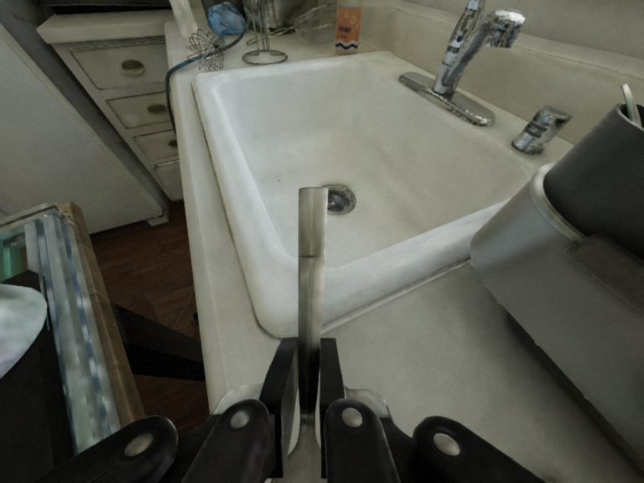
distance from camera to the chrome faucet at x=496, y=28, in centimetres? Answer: approx. 20.9 cm
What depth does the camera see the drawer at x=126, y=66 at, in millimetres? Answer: approx. 893 mm
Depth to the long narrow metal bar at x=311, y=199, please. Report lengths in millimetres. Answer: approx. 138 mm
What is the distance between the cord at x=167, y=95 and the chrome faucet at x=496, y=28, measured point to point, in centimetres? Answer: approx. 67.2 cm
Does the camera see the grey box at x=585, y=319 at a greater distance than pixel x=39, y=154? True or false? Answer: false
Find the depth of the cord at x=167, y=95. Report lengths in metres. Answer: approx. 0.540 m
